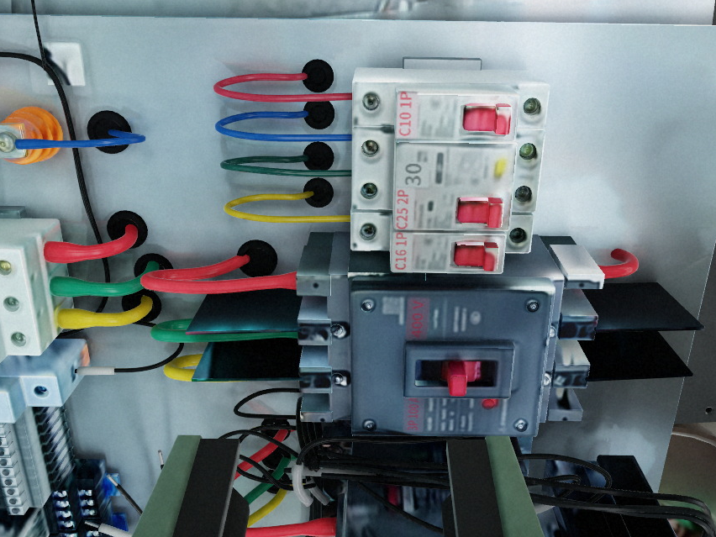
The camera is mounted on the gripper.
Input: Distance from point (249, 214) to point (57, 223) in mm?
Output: 101 millimeters
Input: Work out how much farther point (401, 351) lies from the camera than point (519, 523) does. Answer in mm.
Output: 186 millimeters
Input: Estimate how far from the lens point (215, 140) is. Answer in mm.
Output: 335 millimeters
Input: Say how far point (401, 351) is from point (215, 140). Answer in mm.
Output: 133 millimeters
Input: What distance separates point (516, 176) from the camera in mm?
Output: 291 millimeters
